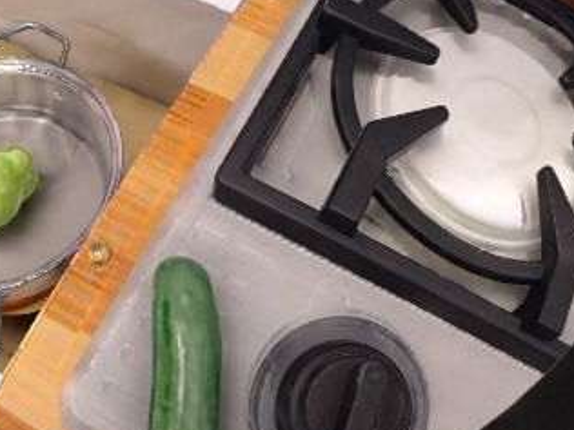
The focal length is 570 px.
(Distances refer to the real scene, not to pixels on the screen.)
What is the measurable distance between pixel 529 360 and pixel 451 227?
4.5 cm

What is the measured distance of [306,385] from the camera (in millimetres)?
133

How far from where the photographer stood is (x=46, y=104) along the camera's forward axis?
0.216 metres

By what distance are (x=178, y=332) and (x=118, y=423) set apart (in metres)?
0.032

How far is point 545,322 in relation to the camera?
14.2 centimetres

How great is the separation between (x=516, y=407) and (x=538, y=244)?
0.539ft

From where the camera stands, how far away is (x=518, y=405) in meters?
0.021

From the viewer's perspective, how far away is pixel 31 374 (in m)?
0.146

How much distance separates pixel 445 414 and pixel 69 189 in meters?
0.155

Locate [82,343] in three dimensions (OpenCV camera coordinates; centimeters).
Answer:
(-5.7, 3.7, 15.1)

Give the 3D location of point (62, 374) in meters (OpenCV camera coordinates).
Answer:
(-0.062, 0.045, 0.147)

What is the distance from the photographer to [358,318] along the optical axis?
152 millimetres

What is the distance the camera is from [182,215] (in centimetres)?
15.6

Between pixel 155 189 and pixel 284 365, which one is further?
pixel 155 189

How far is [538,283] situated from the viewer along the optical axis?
152 millimetres
